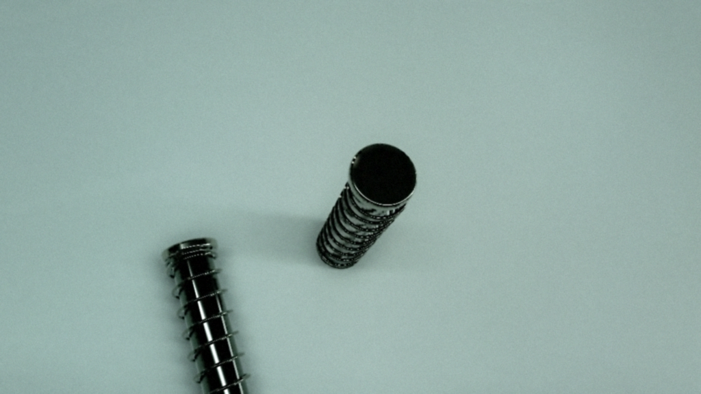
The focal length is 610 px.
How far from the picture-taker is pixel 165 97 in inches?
7.92

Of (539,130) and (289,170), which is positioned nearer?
(289,170)

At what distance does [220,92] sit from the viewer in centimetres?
20.6

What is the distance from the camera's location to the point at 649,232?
0.728ft

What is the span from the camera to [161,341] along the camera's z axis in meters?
0.175

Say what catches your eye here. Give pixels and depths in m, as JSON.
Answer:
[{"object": "silver metal pin", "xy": [391, 170], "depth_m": 0.142}, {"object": "metal spring", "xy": [167, 269], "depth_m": 0.170}]

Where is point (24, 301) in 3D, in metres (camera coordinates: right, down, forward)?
(-0.091, 0.029, 0.171)

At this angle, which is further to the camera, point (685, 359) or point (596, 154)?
point (596, 154)

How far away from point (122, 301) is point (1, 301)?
0.104 ft

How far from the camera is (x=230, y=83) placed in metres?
0.208

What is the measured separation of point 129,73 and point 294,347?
104 millimetres

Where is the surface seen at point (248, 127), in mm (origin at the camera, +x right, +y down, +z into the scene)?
(-34, -23, 204)

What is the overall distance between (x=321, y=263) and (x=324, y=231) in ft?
0.053

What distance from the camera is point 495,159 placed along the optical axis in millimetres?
219

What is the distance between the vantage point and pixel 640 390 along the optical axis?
20.0 cm

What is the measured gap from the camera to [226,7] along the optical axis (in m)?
0.218

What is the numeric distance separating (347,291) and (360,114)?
6.3 centimetres

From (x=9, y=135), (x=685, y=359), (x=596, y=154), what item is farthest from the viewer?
(x=596, y=154)
